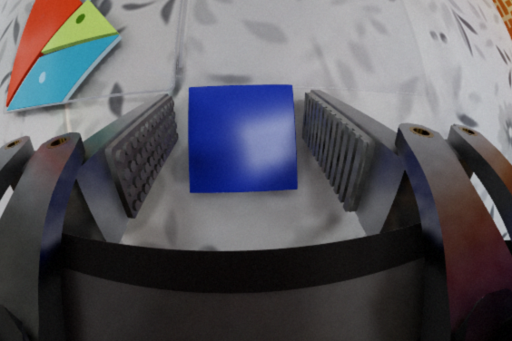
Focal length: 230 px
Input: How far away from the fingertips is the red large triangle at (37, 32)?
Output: 16.3 cm
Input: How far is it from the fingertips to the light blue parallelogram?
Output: 11.4 cm
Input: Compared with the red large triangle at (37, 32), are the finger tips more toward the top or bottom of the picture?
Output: bottom
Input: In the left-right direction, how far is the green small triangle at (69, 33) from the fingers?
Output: left 10.9 cm
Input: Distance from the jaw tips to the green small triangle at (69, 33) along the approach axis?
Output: 2.5 cm
